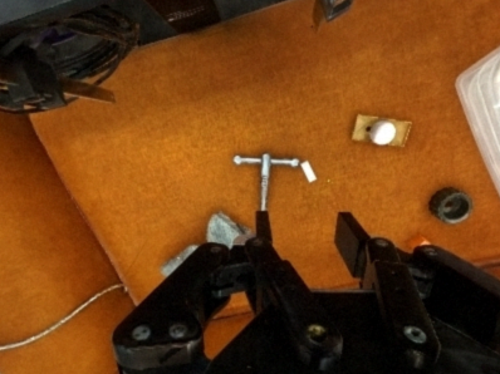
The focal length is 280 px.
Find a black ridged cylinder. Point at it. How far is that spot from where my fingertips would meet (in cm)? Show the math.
Where the fingertips would meet: pixel (301, 226), depth ~ 17.3 cm
Black ridged cylinder: pixel (455, 210), depth ~ 50.4 cm
Ahead = object depth - fingertip depth = 50.4 - 17.3 = 33.1 cm
Right of the fingertips ~ 32.9 cm
Down from the fingertips ~ -0.9 cm
Total distance = sqrt(ahead**2 + right**2 + down**2) = sqrt(33.1**2 + 32.9**2 + (-0.9)**2) = 46.7 cm
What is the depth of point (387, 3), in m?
0.433
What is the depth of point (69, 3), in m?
0.182
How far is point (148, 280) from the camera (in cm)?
59.9
